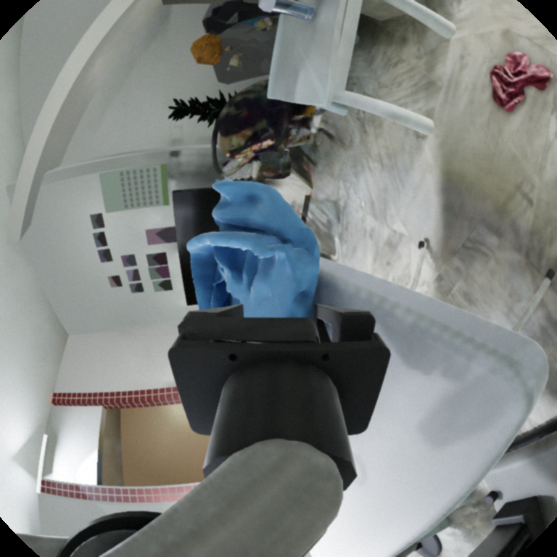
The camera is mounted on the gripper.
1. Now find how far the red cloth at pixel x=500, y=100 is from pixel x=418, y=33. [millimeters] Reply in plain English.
A string stretched from pixel x=418, y=33 to the red cloth at pixel x=500, y=100 would measure 523 millimeters.
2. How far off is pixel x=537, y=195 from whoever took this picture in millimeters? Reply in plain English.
Pixel x=537, y=195 appears at a camera distance of 421 millimeters.
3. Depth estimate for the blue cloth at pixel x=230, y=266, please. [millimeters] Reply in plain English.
The image puts the blue cloth at pixel x=230, y=266 at a depth of 428 millimeters.
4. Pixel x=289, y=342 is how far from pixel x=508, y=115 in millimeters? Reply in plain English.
The straight-line distance between pixel x=508, y=115 and pixel x=289, y=342 is 937 millimeters.
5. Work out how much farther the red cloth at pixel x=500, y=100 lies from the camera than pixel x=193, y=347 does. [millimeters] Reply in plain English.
The difference in camera distance, the red cloth at pixel x=500, y=100 minus pixel x=193, y=347, is 322 millimeters.
